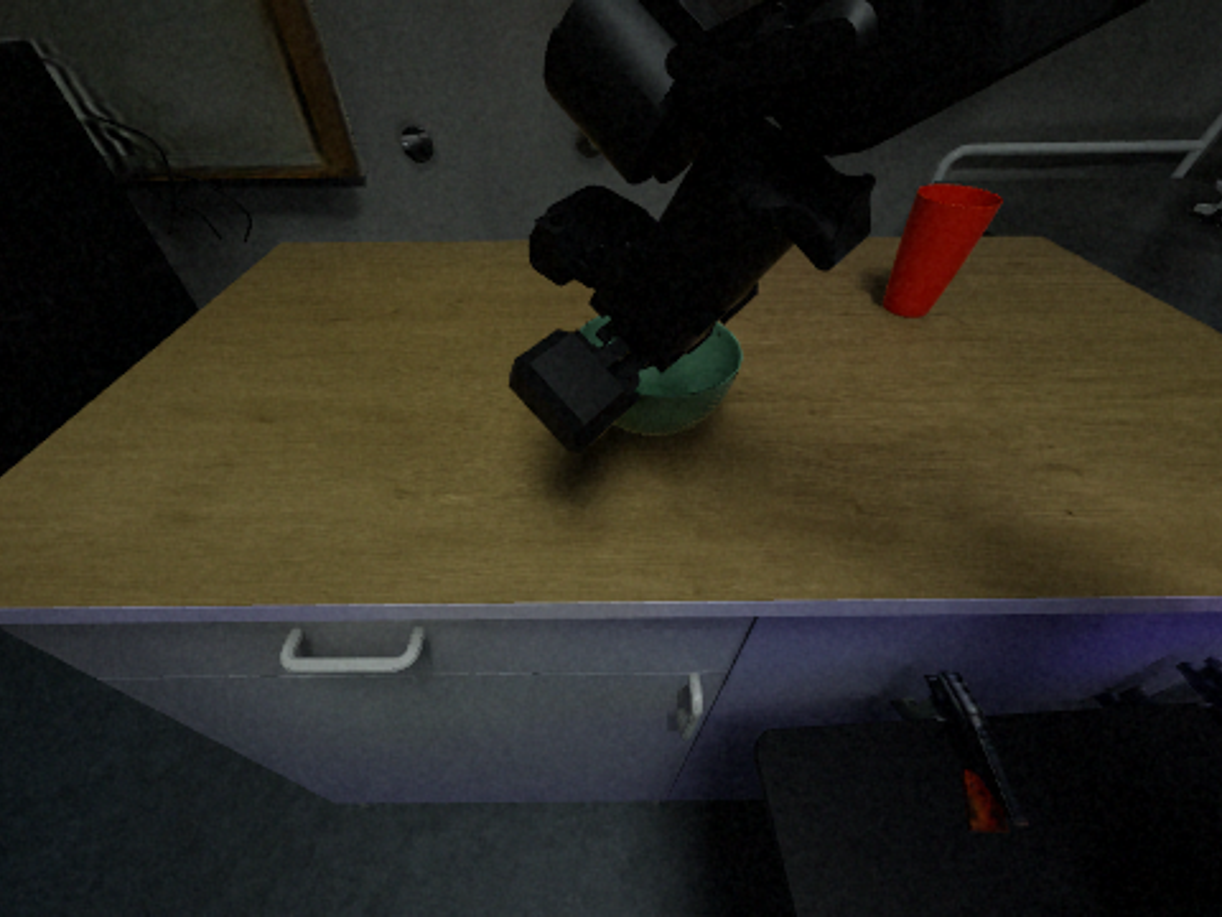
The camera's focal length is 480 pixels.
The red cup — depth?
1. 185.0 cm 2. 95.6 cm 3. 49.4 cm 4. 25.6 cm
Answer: 3
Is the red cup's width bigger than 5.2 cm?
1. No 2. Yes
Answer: 2
